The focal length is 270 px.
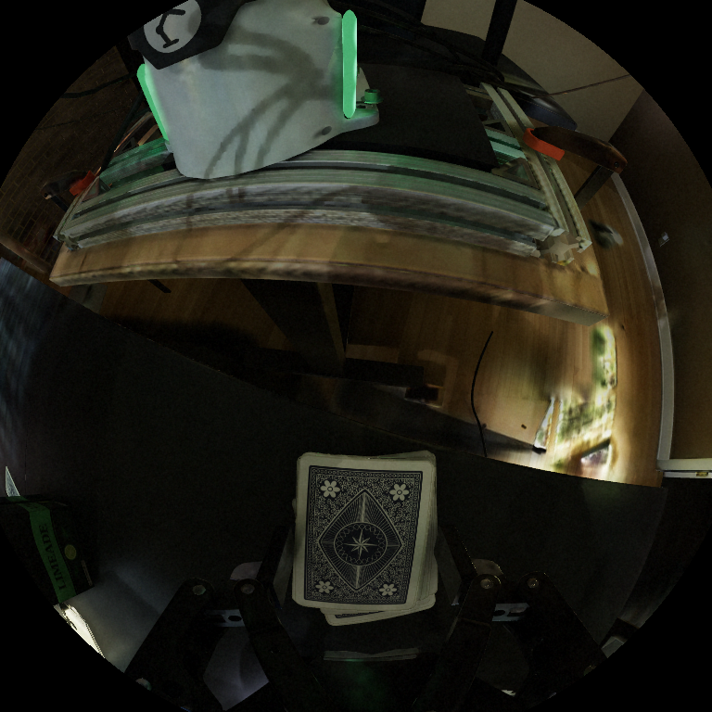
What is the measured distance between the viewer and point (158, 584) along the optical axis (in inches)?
5.55

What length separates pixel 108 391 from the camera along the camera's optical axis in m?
0.185

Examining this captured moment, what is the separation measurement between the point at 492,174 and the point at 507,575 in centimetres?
30.3

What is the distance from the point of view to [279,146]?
123 mm

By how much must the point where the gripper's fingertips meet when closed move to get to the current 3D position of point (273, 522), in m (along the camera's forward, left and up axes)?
(0.043, 0.064, -0.029)

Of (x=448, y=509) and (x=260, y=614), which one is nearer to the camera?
(x=260, y=614)

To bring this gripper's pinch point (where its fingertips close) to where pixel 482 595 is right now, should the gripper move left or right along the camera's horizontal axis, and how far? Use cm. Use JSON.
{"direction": "right", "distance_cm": 4.0}

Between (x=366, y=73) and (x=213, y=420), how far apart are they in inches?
14.49

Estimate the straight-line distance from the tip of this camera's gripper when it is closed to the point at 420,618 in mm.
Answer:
132

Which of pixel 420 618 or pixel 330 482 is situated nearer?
pixel 330 482

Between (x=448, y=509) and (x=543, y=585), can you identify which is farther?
(x=448, y=509)

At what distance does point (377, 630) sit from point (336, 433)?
178 millimetres

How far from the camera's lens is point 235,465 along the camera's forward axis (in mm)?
173

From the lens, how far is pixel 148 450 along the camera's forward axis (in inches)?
6.84

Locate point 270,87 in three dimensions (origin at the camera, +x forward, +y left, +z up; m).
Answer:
(0.088, 0.046, 0.143)

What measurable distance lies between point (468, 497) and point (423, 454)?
0.084 m

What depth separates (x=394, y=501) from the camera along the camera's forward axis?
0.372 feet

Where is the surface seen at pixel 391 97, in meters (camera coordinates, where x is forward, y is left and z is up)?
(0.156, -0.031, 0.222)

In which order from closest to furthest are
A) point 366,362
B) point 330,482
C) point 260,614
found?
point 260,614 < point 330,482 < point 366,362

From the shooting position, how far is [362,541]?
0.355 ft

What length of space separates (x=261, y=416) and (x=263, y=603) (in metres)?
0.133

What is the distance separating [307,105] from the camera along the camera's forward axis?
0.354 feet

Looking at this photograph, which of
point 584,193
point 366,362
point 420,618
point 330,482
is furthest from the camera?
point 366,362

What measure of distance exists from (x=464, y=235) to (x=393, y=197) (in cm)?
5.4

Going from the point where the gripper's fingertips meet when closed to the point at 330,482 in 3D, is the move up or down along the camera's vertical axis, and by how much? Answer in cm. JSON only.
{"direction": "up", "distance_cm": 3.2}

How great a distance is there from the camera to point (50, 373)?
18.9 cm

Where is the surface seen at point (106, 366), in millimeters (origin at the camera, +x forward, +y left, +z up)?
(191, 252, -11)
